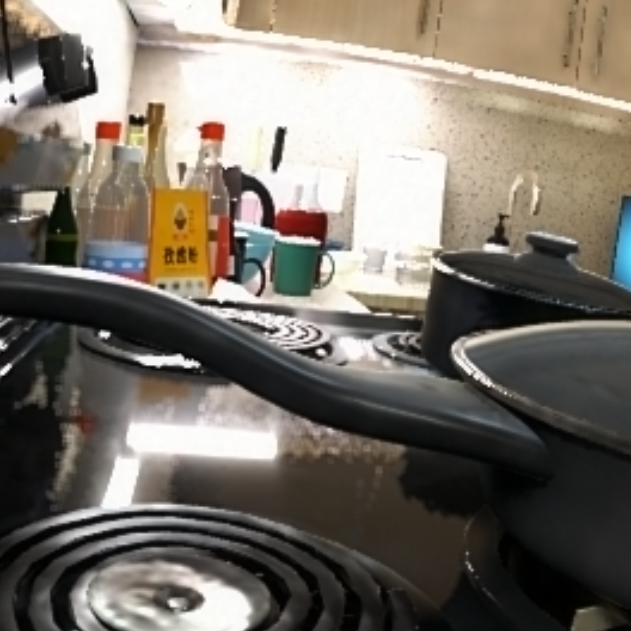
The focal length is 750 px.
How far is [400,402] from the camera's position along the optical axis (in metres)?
0.23

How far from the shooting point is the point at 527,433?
0.733 feet

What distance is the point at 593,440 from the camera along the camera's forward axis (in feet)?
0.65

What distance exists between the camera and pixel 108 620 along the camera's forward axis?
7.59 inches

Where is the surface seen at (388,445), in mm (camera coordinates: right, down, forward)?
(41, 74, 420)

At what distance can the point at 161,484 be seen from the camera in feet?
1.08

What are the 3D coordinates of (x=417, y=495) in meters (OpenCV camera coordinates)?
(0.048, 0.086, 0.348)

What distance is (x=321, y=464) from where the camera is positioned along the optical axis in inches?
14.89

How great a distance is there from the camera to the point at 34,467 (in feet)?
1.08

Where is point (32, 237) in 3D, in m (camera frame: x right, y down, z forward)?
(-0.280, -0.079, 0.708)

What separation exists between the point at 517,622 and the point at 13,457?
0.792ft

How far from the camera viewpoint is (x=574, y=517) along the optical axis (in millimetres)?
219

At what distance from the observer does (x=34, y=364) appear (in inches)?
20.17
